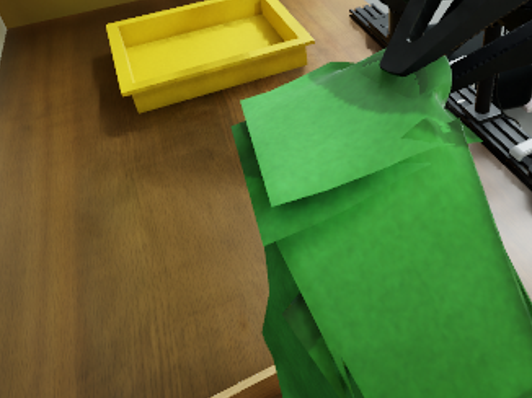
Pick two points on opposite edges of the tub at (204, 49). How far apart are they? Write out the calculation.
Physical size ≈ 35.3 cm
Opposite edges: (115, 70), (301, 26)
Size in pixels = √((301 - 115)² + (70 - 26)²) = 191 px
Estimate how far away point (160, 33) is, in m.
1.13
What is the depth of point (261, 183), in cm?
19.4
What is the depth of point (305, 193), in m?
0.17
